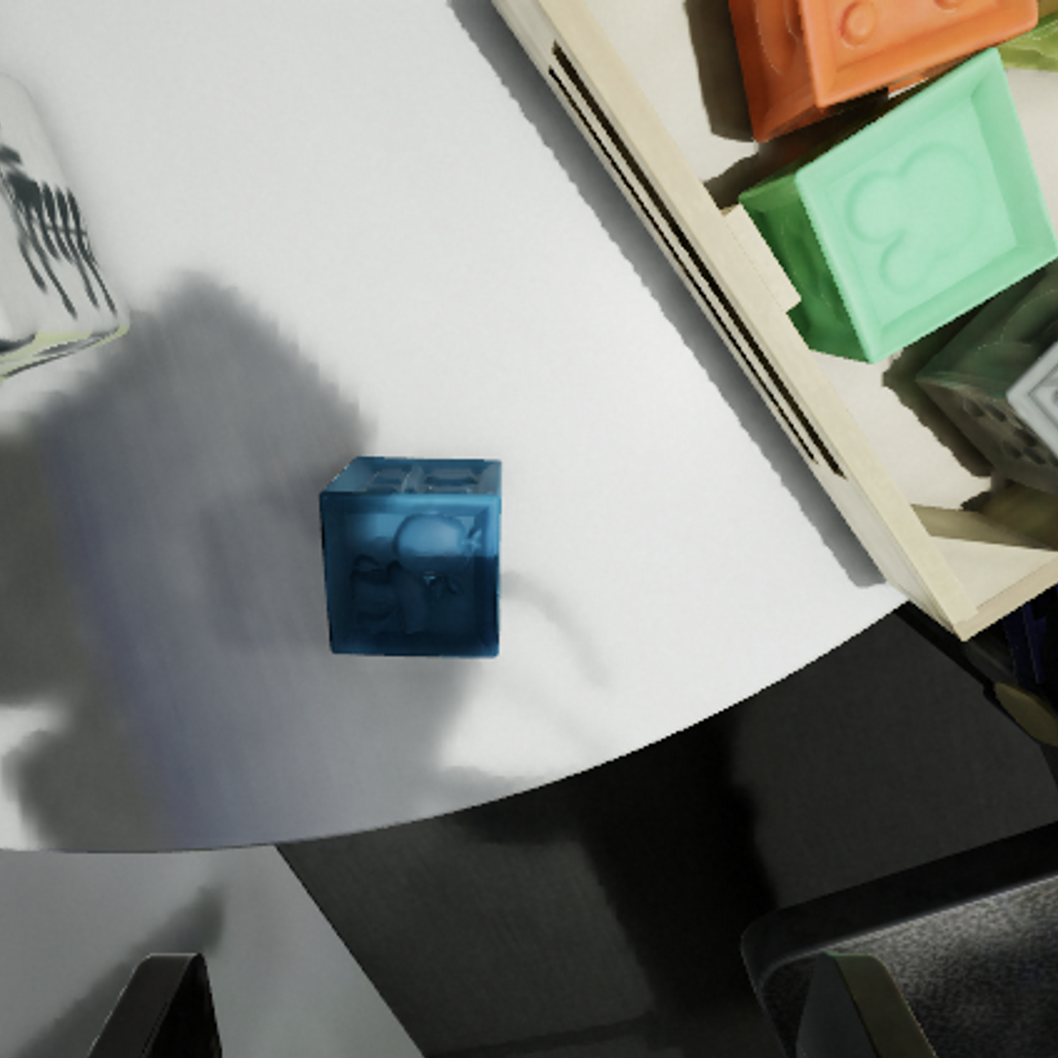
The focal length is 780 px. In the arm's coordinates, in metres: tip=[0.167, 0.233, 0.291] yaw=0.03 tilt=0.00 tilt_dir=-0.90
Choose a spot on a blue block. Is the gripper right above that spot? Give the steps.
Blue block: pixel (383, 537)
Spot straight below the gripper: (507, 531)
Error right in the picture ≈ -0.039 m
Error up in the picture ≈ 0.014 m
Picture right, in the arm's axes = (cos(yaw), sin(yaw)) = (cos(0.03), sin(0.03)) = (1.000, 0.030)
Picture up, in the arm's axes = (-sin(yaw), cos(yaw)) = (-0.030, 1.000)
Move = error right · picture right + error up · picture up = -0.039 · (1.000, 0.030) + 0.014 · (-0.030, 1.000) = (-0.039, 0.013) m
Goal = tip + move = (0.167, 0.233) + (-0.039, 0.013) = (0.128, 0.246) m
Distance to move = √((-0.039)² + 0.013²) = 0.041 m
Lined up (within 0.02 m)? 0.041 ≥ 0.02, so no
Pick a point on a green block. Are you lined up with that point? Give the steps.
Green block: pixel (879, 278)
Spot straight below the gripper: (507, 531)
Error right in the picture ≈ 0.100 m
Error up in the picture ≈ 0.086 m
Picture right, in the arm's axes = (cos(yaw), sin(yaw)) = (cos(0.03), sin(0.03)) = (1.000, 0.030)
Picture up, in the arm's axes = (-sin(yaw), cos(yaw)) = (-0.030, 1.000)
Move = error right · picture right + error up · picture up = 0.100 · (1.000, 0.030) + 0.086 · (-0.030, 1.000) = (0.097, 0.089) m
Goal = tip + move = (0.167, 0.233) + (0.097, 0.089) = (0.264, 0.322) m
Distance to move = √(0.097² + 0.089²) = 0.132 m
Lined up (within 0.02 m)? 0.132 ≥ 0.02, so no
